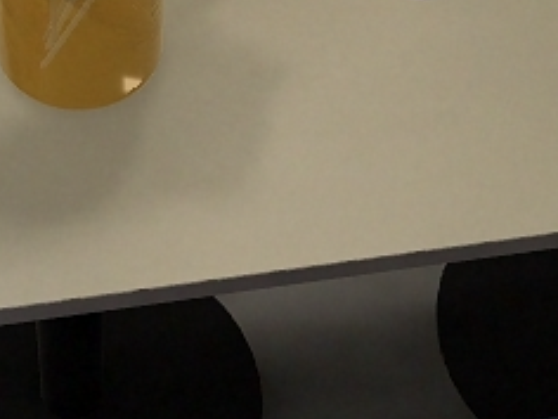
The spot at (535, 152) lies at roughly one hundred fifty-five centimetres from the camera.
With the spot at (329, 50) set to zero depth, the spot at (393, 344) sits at seventy-three centimetres.
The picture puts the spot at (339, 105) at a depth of one hundred fifty-six centimetres.
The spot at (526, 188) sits one hundred fifty-three centimetres from the camera.
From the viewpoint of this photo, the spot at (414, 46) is one hundred sixty centimetres away.
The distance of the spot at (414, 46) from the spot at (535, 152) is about fifteen centimetres.
